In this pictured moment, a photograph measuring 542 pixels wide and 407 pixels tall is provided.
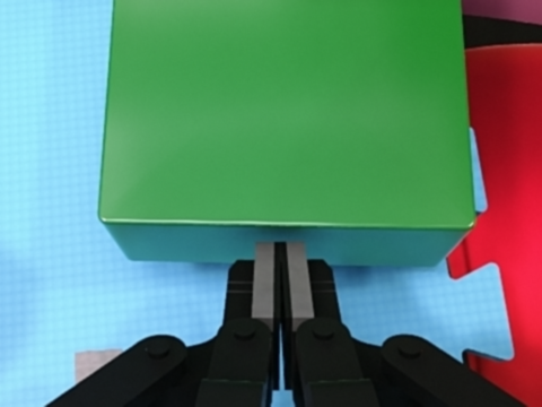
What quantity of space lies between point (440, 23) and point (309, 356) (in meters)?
0.111

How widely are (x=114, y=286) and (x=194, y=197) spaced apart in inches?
3.59

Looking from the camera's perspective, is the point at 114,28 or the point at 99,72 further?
the point at 99,72

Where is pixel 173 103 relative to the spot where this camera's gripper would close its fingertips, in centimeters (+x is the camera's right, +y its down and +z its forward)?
(-3.0, -5.0, 0.4)

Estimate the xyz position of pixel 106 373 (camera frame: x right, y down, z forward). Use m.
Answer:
(-0.034, 0.035, 0.143)

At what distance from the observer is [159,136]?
19.3cm

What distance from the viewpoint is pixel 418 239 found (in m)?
0.198

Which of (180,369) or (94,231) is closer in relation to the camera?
(180,369)

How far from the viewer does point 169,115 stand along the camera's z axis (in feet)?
0.640

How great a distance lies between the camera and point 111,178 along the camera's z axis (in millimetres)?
190

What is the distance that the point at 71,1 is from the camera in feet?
0.980

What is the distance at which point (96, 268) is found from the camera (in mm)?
266

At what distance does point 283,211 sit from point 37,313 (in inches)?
4.83

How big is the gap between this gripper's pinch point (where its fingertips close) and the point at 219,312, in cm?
7.5

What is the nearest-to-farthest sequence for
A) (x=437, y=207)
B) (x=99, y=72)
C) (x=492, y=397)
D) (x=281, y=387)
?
(x=492, y=397) < (x=437, y=207) < (x=281, y=387) < (x=99, y=72)

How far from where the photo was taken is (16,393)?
0.253 meters

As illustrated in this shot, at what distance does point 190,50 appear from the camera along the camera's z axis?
0.659ft

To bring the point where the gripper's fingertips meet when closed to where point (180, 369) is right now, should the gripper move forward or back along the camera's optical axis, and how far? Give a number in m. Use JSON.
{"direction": "back", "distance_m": 0.046}

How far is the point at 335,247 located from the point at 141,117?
0.221 ft

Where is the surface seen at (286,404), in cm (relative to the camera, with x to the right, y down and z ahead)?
(0.6, 7.2, 25.3)

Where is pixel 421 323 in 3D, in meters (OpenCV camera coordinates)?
(0.056, 0.045, 0.262)

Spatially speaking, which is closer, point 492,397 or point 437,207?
point 492,397

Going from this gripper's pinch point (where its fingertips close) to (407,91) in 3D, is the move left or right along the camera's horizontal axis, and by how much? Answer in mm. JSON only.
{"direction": "right", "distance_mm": 36}

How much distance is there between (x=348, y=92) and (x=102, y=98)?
0.416ft

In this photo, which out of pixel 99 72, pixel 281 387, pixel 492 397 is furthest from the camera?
pixel 99 72

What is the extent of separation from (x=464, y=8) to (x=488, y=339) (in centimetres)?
20.7

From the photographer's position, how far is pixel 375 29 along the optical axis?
0.670 ft
